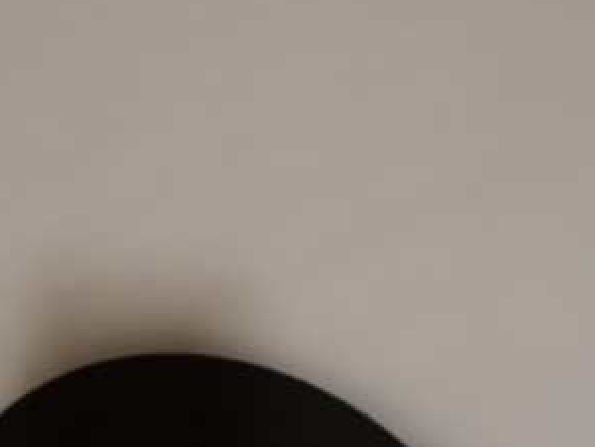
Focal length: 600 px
Let me know the depth of the point at (494, 222). Tell me briefly.
That's 12 cm.
Estimate the camera's range to the point at (478, 171). Tell me briefly.
Somewhere near 13 cm.
Camera distance of the point at (567, 200)? Tell me briefly.
I'd estimate 12 cm.
If I'm looking through this camera, how far away is the point at (340, 167)? Tell me briefly.
13 cm or so.
